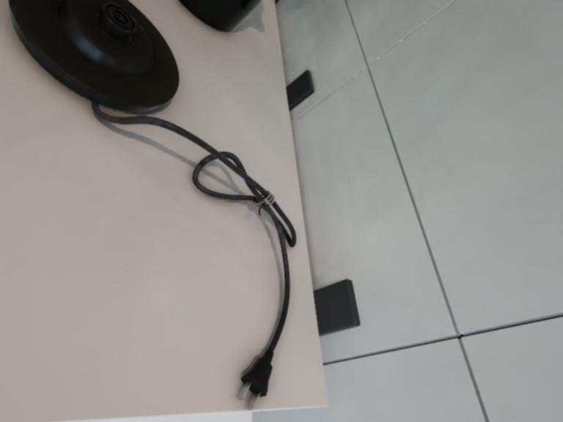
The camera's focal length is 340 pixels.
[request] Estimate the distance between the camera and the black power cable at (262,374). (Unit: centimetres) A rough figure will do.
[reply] 29 centimeters
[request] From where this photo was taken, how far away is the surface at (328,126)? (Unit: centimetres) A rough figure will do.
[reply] 52 centimeters
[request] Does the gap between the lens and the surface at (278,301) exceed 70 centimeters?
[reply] nope
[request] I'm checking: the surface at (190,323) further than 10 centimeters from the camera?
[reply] yep
